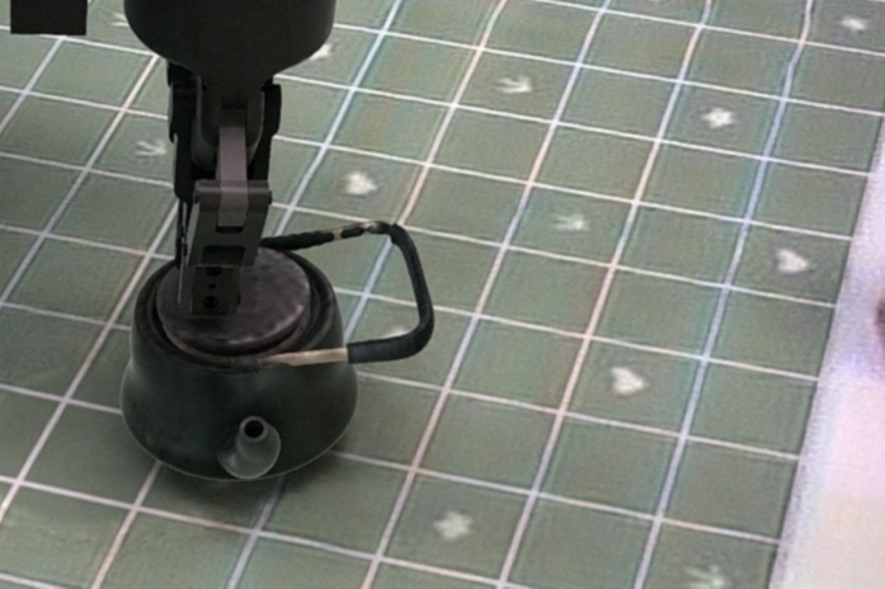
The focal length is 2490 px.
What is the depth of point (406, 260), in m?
0.990
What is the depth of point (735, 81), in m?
1.199
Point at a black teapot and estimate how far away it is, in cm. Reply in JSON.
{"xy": [299, 386], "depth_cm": 95.7}
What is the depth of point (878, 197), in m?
1.129
